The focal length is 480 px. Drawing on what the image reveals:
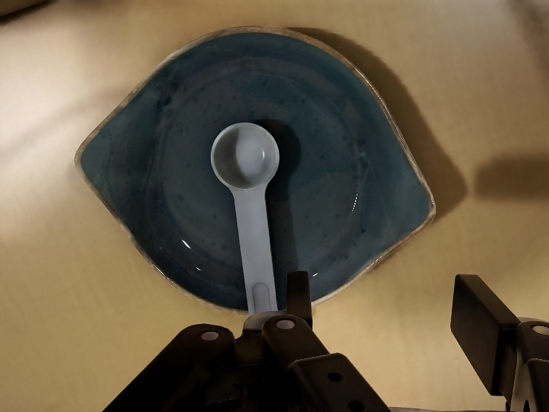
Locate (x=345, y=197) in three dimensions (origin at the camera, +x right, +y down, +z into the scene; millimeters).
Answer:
(48, -6, 327)

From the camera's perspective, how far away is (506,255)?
13.64 inches

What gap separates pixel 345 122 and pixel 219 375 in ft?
0.757

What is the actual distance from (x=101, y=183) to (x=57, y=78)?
8.7cm

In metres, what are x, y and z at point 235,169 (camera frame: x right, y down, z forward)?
(-0.026, -0.024, 0.320)

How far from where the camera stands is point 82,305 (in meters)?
0.364

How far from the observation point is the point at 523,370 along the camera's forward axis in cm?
10.4

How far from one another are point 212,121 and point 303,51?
7.4 centimetres

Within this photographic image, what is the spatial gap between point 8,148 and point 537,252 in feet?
1.253

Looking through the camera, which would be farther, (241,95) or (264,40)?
(241,95)

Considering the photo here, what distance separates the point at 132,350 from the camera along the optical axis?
1.220 ft

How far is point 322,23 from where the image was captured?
313 millimetres

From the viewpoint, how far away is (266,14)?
313mm

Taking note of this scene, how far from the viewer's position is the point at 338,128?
316mm

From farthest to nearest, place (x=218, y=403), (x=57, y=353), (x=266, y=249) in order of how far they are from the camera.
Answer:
(x=57, y=353) > (x=266, y=249) > (x=218, y=403)

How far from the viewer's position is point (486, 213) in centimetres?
34.0

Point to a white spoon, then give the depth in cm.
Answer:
(233, 157), 32.0 cm

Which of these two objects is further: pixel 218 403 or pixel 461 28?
pixel 461 28
